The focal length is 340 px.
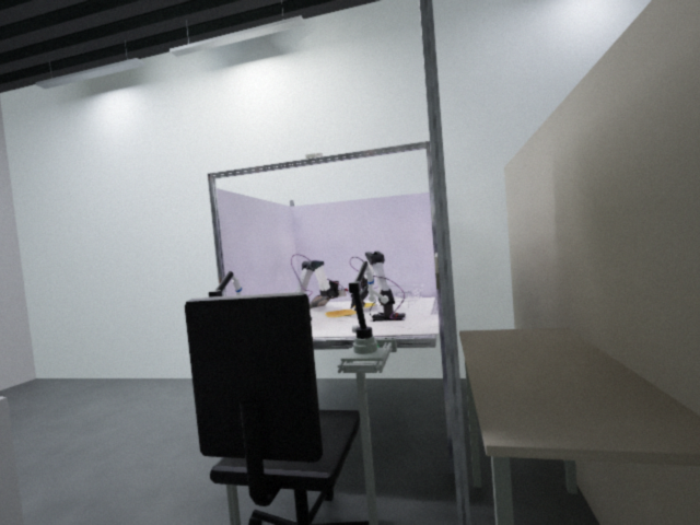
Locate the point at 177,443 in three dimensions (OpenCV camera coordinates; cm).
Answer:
(-116.0, 122.1, 234.5)

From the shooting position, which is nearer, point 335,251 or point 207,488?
point 207,488

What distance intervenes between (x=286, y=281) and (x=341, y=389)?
105.8cm

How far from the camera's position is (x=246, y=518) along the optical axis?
160.1cm

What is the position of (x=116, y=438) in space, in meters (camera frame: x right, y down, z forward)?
(-1.672, 1.258, 2.513)

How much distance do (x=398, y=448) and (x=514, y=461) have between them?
2.086 ft

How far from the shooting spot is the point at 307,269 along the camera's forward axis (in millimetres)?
2278

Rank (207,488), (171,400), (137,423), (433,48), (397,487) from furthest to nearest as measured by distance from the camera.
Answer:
1. (171,400)
2. (137,423)
3. (207,488)
4. (397,487)
5. (433,48)

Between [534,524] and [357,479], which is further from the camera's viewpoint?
[357,479]

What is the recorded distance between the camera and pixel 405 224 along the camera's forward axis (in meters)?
2.77

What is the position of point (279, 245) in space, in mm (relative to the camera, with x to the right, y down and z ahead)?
(-563, -137, 2750)

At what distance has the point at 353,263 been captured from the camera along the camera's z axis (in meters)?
2.92

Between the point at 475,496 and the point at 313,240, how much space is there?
2131 millimetres

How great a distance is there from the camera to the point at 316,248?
299.8cm

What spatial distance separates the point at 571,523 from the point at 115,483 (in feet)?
7.64

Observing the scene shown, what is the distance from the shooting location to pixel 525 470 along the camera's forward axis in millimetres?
1701

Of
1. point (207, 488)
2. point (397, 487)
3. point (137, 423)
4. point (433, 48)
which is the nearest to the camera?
point (433, 48)

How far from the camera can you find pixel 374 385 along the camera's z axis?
2.96m

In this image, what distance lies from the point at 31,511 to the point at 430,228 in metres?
2.91

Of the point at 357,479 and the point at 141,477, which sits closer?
the point at 357,479

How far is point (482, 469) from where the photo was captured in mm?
1745

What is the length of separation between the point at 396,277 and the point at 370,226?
1.563 feet

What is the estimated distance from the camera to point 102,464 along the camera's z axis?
2193mm
